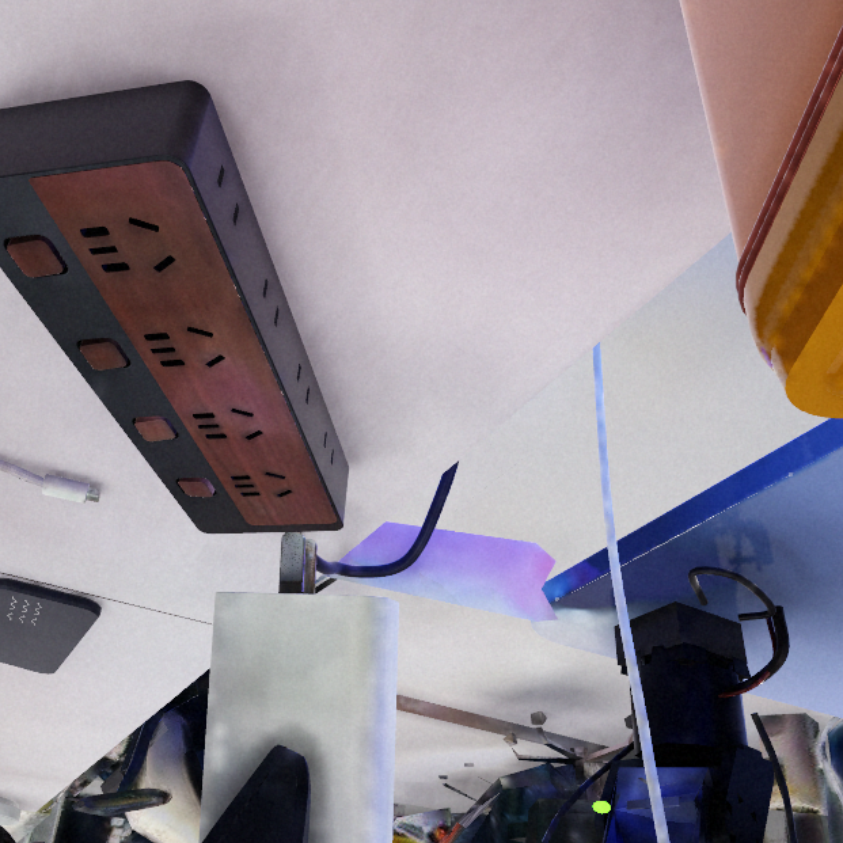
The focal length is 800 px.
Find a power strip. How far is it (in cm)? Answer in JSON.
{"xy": [110, 185], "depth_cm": 20.3}
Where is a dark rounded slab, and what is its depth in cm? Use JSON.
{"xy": [45, 641], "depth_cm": 59.4}
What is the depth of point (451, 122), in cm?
21.5
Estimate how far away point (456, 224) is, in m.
0.244
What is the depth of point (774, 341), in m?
0.100
